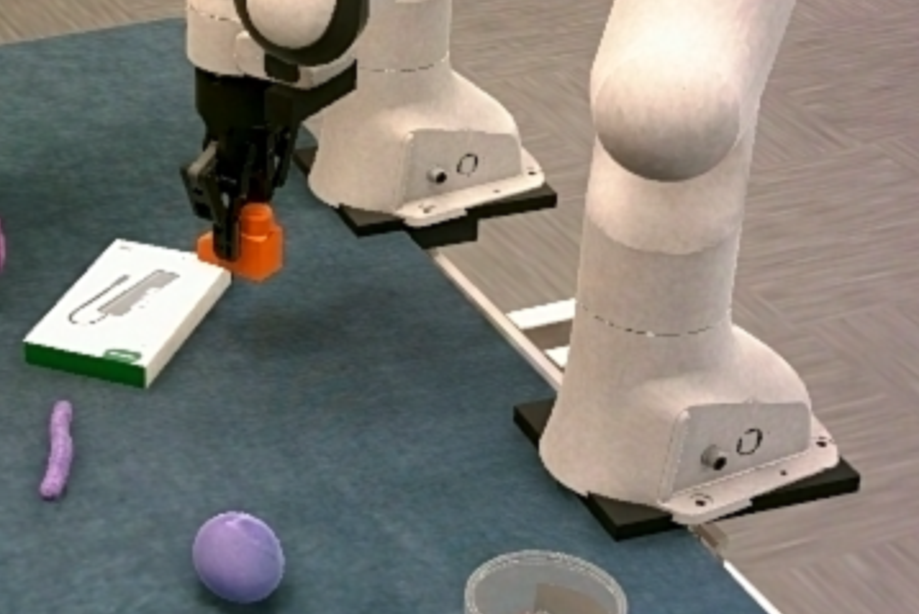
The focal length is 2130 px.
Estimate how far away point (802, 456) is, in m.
1.61
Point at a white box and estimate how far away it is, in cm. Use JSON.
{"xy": [134, 309], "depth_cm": 181.6}
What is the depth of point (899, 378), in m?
3.13
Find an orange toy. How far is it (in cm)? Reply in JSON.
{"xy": [257, 260], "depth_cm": 172.7}
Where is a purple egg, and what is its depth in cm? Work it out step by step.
Location: (240, 563)
Endpoints: (192, 558), (282, 558)
Size in the image = 282 − 192 = 90 px
Physical size ≈ 6.3 cm
Distance from the camera = focal length × physical size ÷ size in the image = 2130 × 6.3 ÷ 90 = 149.1 cm
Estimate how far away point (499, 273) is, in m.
3.42
